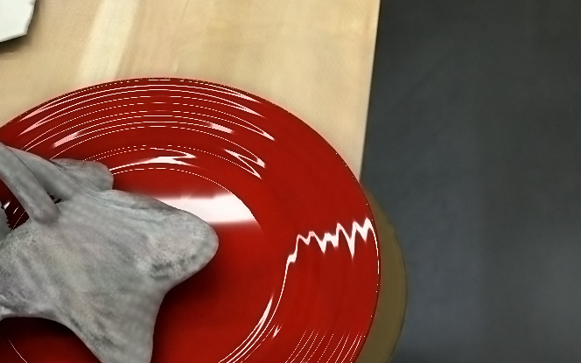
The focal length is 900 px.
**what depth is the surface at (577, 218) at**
About 1756 millimeters.

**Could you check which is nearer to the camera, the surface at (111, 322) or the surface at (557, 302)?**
The surface at (111, 322).

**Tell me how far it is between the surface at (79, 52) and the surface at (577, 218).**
About 1354 millimeters.

